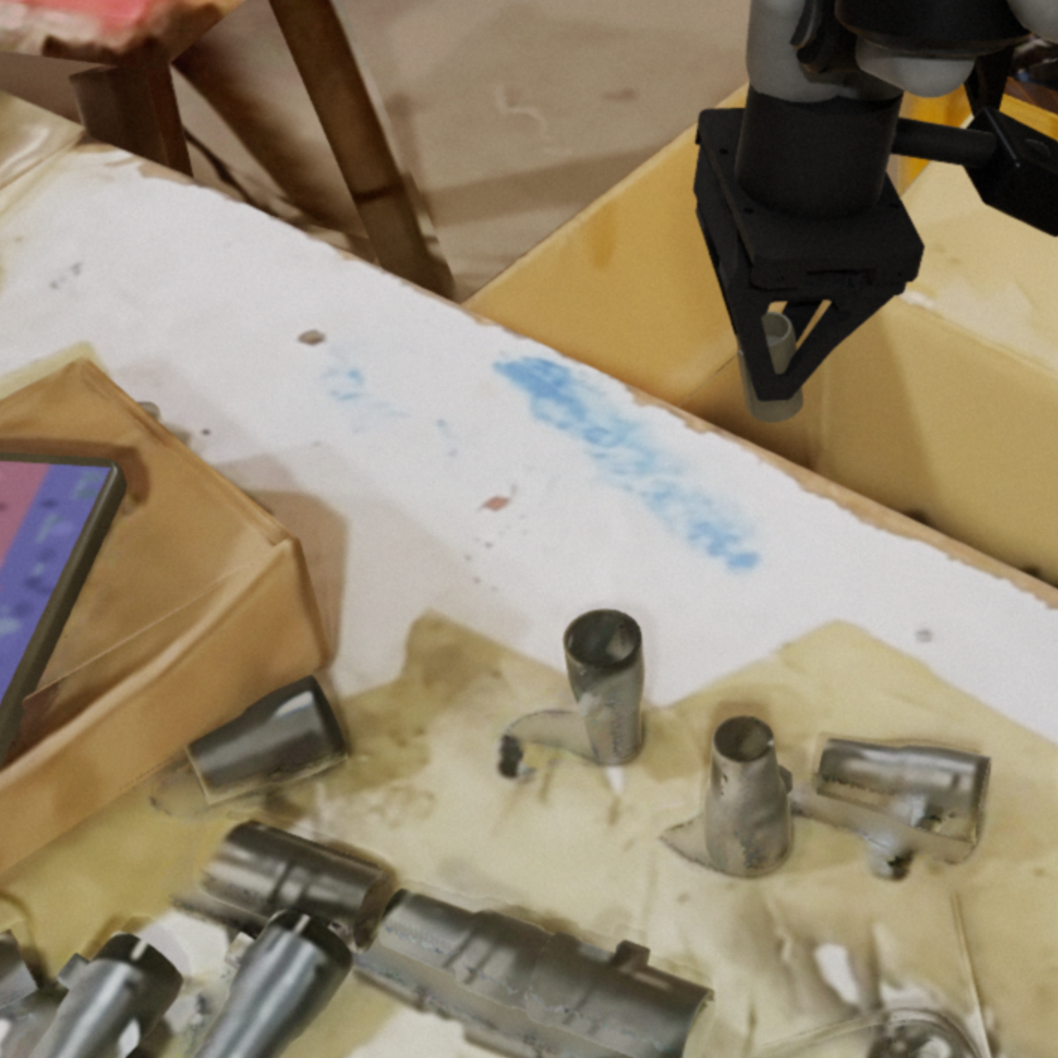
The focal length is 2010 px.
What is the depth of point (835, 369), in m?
1.223
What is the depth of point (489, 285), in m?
1.009
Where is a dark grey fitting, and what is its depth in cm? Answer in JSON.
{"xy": [616, 721], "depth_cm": 58.1}
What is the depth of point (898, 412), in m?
1.206
